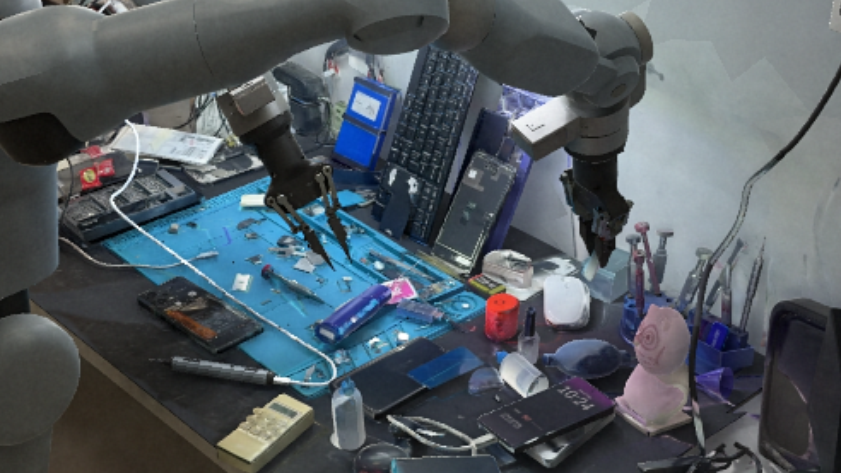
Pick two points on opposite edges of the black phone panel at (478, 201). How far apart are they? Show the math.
Actual size ≈ 16.5 cm
Edge pixels: (439, 269), (502, 161)
Size in pixels = √((502 - 439)² + (269 - 161)²) = 125 px
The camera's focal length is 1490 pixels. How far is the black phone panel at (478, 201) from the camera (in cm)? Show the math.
Distance = focal length · actual size / size in pixels = 1490 · 16.5 / 125 = 196.7 cm
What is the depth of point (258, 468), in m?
1.62
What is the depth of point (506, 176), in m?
1.97
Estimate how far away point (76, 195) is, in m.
2.13
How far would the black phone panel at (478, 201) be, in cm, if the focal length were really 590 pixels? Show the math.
Distance = focal length · actual size / size in pixels = 590 · 16.5 / 125 = 77.9 cm
